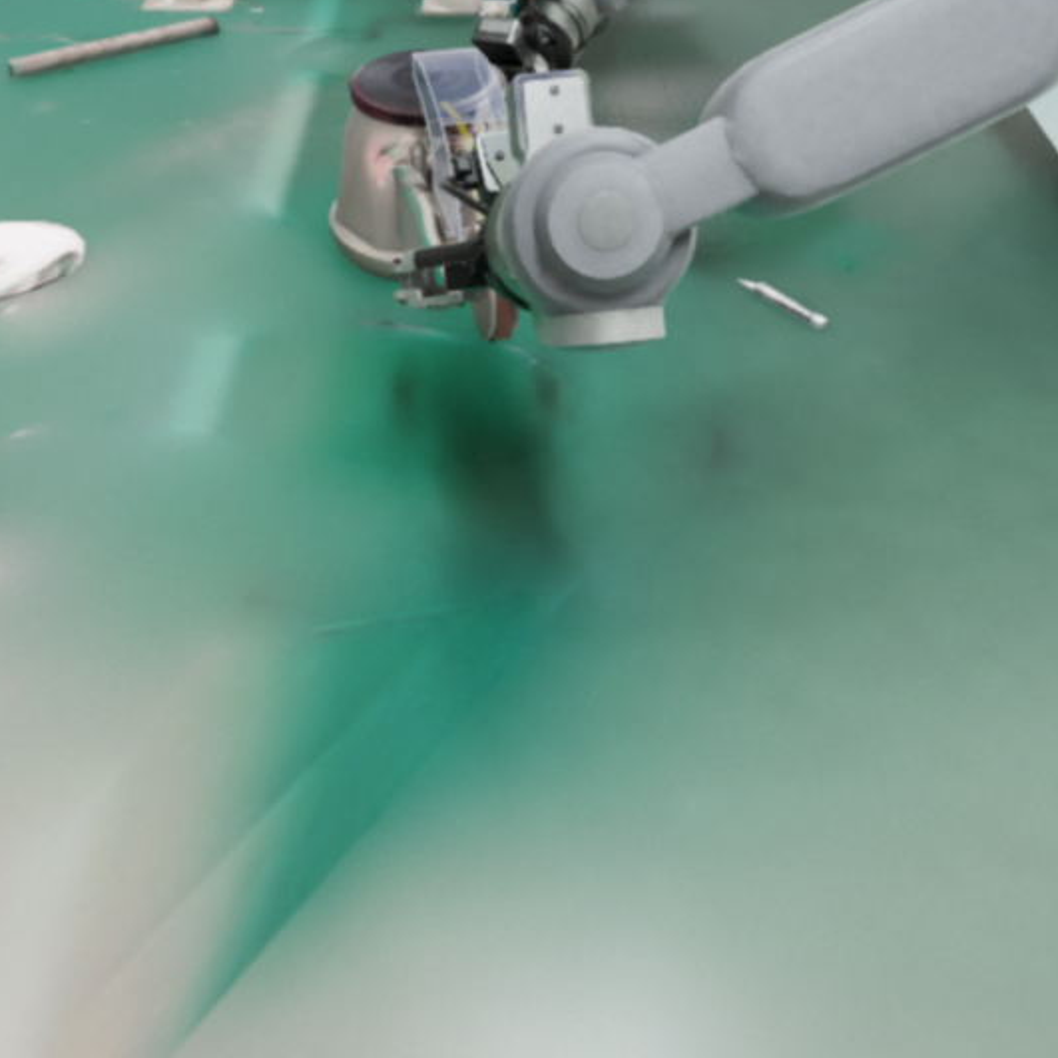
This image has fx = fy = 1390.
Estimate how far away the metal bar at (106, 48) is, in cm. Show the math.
Real size ≈ 22.5 cm
Edge pixels: (9, 69), (217, 25)
Size in the image = √((217 - 9)² + (69 - 25)²) = 213 px
Distance from the camera = focal length × real size / size in the image = 1390 × 22.5 / 213 = 146.8 cm
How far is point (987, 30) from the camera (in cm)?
61.2
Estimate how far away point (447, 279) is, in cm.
85.1
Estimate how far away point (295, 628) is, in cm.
80.7
